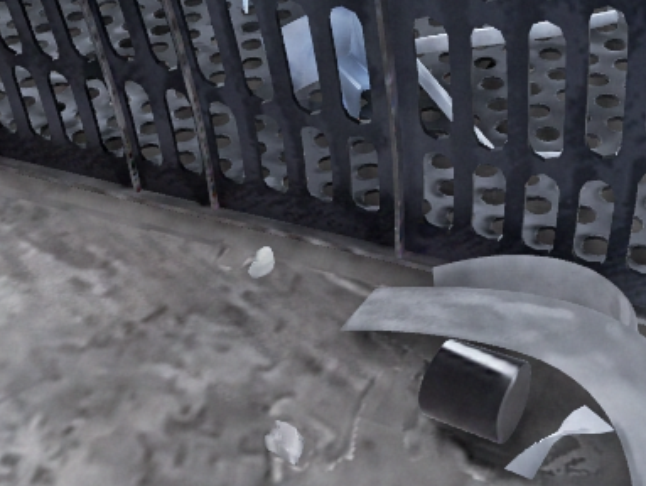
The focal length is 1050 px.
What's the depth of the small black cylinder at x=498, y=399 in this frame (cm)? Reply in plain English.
The small black cylinder at x=498, y=399 is at a depth of 24.8 cm.
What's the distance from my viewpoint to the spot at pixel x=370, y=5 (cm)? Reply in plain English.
The z-distance from the camera to the spot at pixel x=370, y=5 is 27.1 cm.
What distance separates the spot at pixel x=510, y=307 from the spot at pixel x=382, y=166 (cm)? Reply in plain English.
From the spot at pixel x=510, y=307 to the spot at pixel x=382, y=166 it is 6.2 cm.
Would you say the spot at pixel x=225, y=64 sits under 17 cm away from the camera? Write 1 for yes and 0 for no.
0
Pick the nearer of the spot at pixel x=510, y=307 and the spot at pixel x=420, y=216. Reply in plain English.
From the camera's viewpoint, the closer of the spot at pixel x=510, y=307 and the spot at pixel x=420, y=216 is the spot at pixel x=510, y=307.
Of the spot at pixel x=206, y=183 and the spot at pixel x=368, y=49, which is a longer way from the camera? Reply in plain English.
In terms of distance to the camera, between the spot at pixel x=206, y=183 and the spot at pixel x=368, y=49 the larger belongs to the spot at pixel x=206, y=183.
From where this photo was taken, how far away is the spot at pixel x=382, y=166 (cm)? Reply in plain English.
In camera coordinates, the spot at pixel x=382, y=166 has a depth of 30.6 cm.
